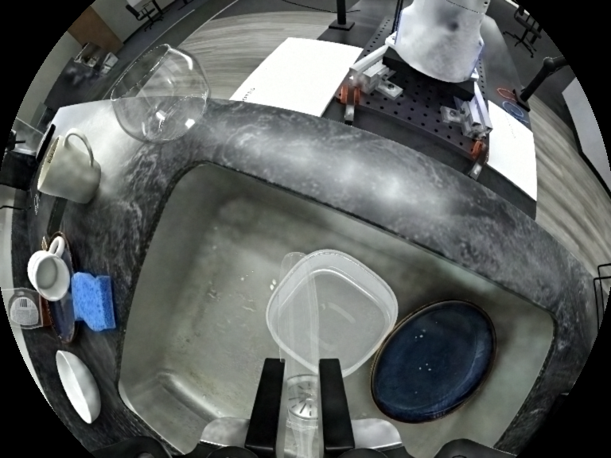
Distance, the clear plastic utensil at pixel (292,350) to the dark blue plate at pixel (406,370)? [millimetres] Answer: 289 mm
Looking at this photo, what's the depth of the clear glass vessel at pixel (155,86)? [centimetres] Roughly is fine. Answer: 14 cm
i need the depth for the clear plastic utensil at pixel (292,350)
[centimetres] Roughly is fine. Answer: 6 cm
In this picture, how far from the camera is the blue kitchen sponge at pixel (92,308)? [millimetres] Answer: 165 mm
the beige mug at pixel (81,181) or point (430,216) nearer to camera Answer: point (430,216)
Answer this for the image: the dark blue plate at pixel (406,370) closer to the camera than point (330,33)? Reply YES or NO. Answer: YES
